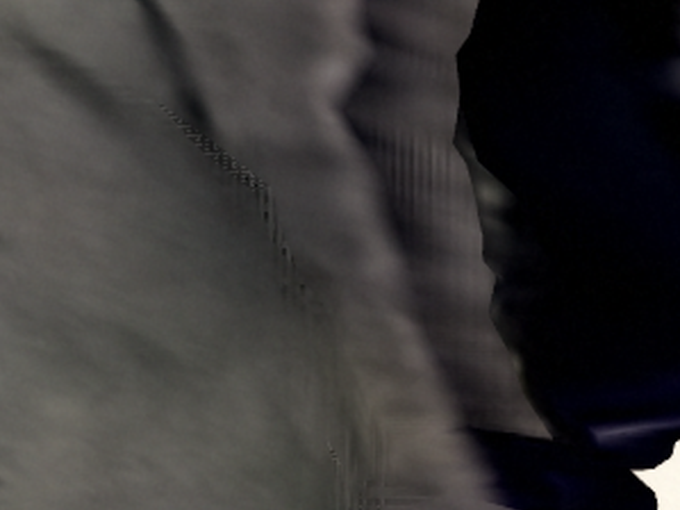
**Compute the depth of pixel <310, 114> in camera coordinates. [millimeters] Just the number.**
247

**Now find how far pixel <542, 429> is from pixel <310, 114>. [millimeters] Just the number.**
127

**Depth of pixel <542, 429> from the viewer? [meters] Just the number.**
0.307

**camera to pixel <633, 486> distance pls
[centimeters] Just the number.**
31.2

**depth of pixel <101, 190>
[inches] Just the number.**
10.7

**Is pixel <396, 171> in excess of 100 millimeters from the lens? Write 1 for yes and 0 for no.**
1

